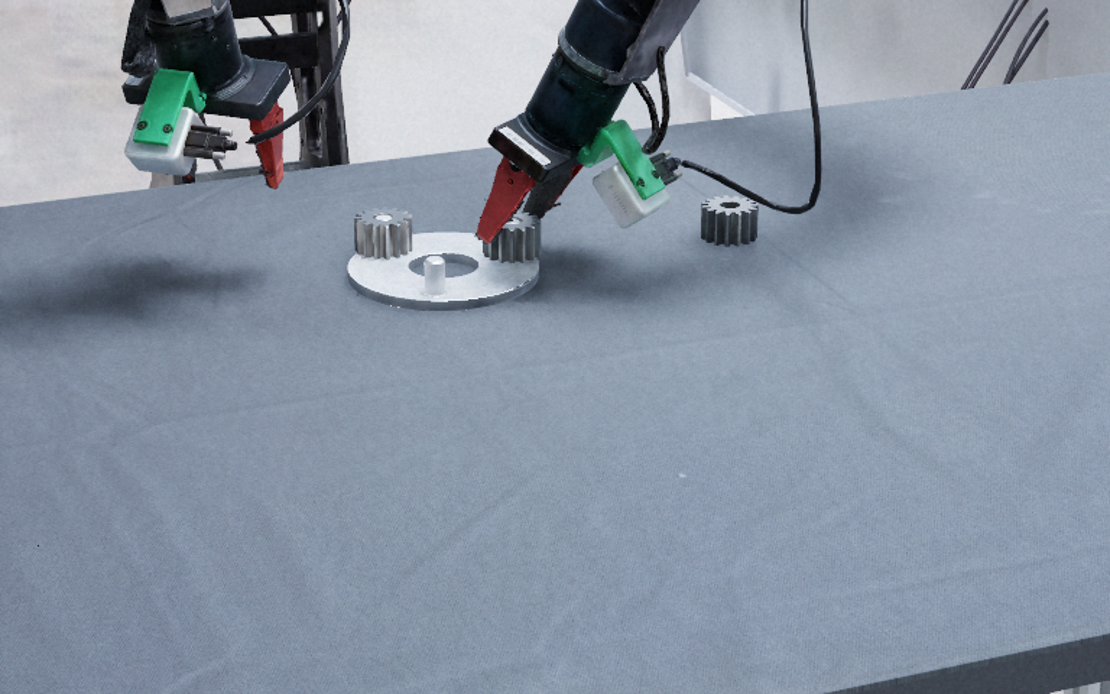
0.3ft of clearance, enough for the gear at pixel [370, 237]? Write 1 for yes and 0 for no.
1
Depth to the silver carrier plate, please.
6ft
